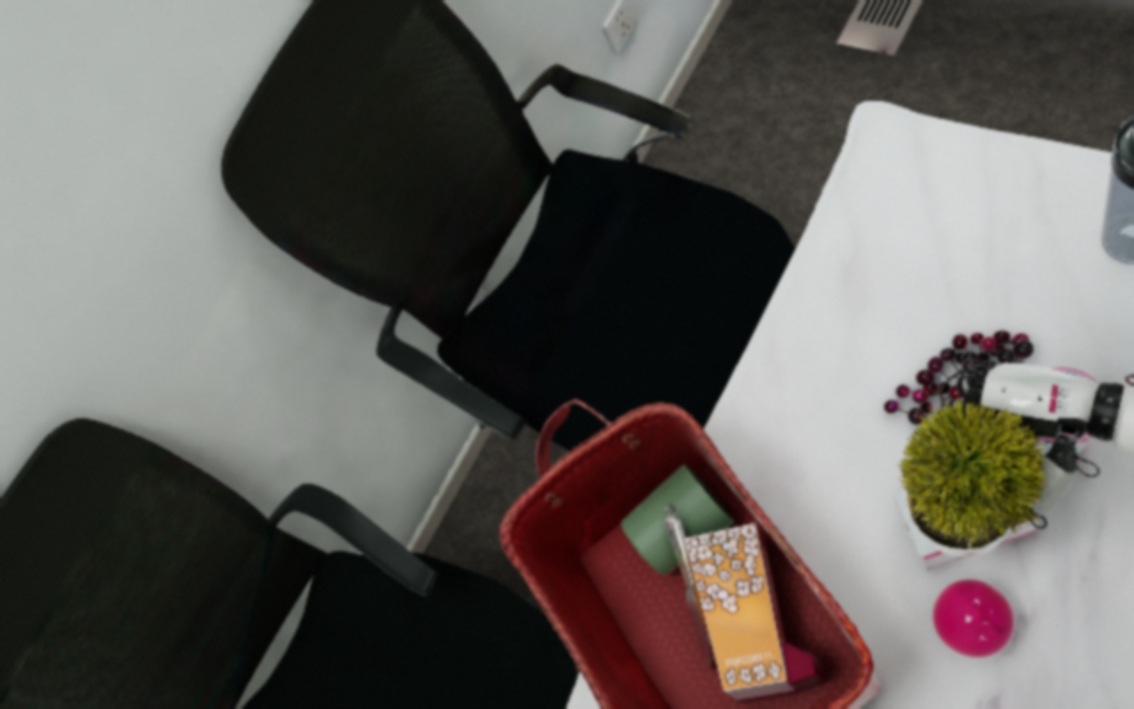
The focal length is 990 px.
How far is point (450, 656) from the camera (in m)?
1.550
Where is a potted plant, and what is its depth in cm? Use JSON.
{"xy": [955, 481], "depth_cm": 80.2}
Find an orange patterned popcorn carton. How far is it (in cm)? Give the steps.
Pixel: (757, 649)
Edge pixels: (722, 530), (759, 696)
Size in pixels = √((759 - 722)² + (696 - 530)²) = 170 px
Physical size ≈ 17.7 cm
Depth = focal length · physical size / size in pixels = 990 · 17.7 / 170 = 103.1 cm
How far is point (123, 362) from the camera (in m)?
1.373
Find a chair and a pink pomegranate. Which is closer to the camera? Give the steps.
Chair: pixel (388, 151), depth ≈ 154.9 cm
Pink pomegranate: pixel (970, 605), depth ≈ 99.0 cm
Comparison: 99.0 < 154.9
Answer: pink pomegranate
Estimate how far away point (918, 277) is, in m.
1.218
